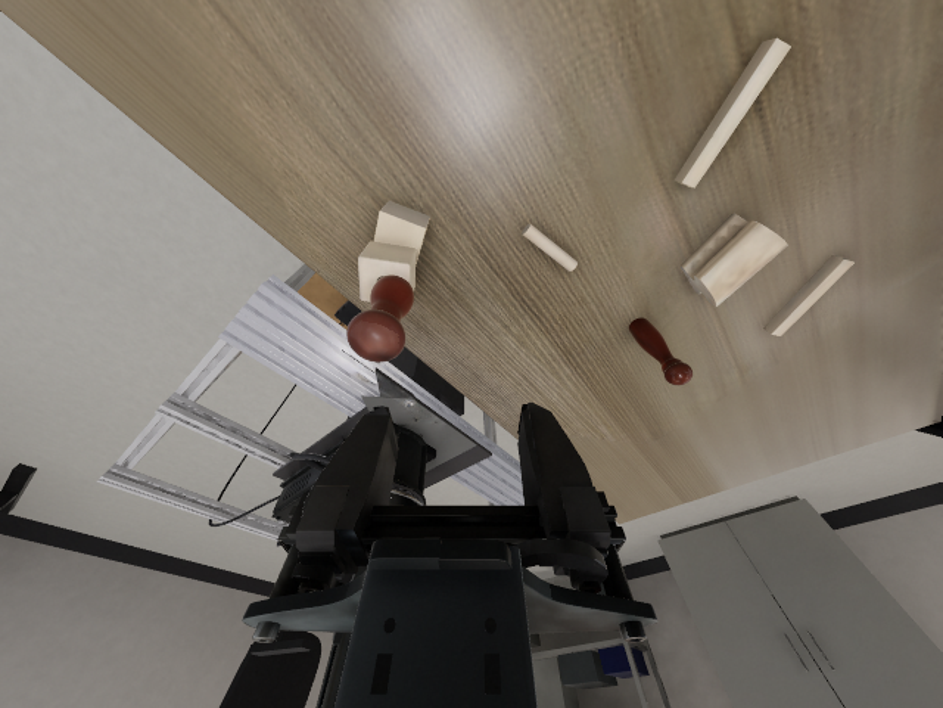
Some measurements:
How much further along its pointing direction must the tool tip go to reach the level of the wooden square stick near (758, 70)? Give it in metres.
0.136 m forward.
What is the lateral distance, with direction, from the gripper tips to the dark red wooden pin near (643, 329)? Give it in metres.
It's 0.149 m right.
Left or right of the claw is the cube near (402, 260)?
Easy: left.
Project the fingertip-to-cube near (402, 260) vector onto the approach axis: how long is it? Give it in metres.
Around 0.091 m to go.
